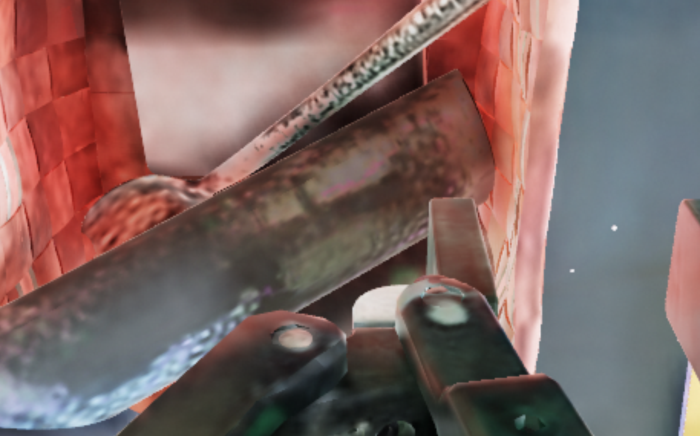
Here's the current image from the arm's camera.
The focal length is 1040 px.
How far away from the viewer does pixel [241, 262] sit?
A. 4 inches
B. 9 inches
B
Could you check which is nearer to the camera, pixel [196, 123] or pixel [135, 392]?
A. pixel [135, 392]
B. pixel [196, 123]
A
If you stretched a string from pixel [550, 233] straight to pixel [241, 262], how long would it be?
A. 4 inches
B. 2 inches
A
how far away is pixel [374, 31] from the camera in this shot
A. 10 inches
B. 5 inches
A
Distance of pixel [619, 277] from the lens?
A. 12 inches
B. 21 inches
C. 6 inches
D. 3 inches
A
